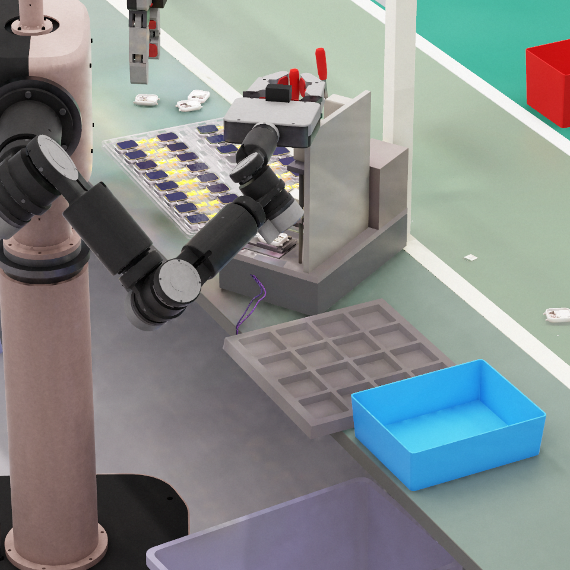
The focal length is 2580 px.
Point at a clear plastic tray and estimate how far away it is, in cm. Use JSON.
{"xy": [212, 155], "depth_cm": 505.3}
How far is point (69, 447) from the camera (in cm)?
460.2
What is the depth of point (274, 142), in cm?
412.2
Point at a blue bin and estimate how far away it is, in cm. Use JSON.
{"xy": [480, 411], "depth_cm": 424.2}
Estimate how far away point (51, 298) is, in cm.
444.5
